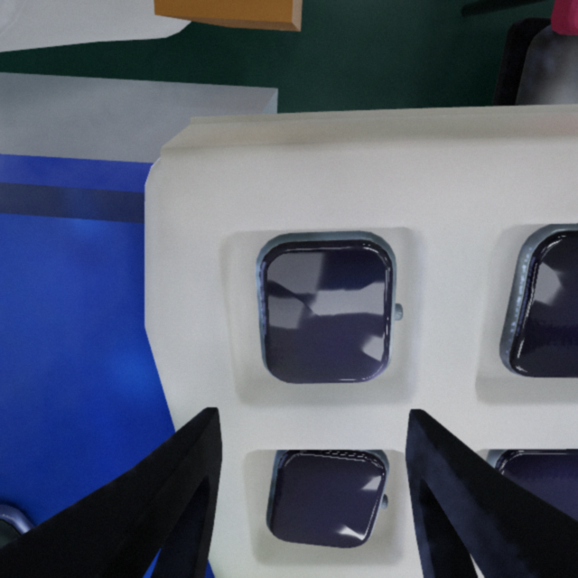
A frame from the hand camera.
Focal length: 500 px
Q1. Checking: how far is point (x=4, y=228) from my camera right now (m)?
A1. approx. 0.182 m

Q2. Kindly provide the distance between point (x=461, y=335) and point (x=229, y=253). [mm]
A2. approx. 71 mm

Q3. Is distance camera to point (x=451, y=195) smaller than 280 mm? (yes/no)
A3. yes

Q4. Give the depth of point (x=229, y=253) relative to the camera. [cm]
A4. approx. 14.5 cm

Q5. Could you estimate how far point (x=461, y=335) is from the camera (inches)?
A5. approx. 5.7 in

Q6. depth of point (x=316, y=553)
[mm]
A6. approx. 192 mm

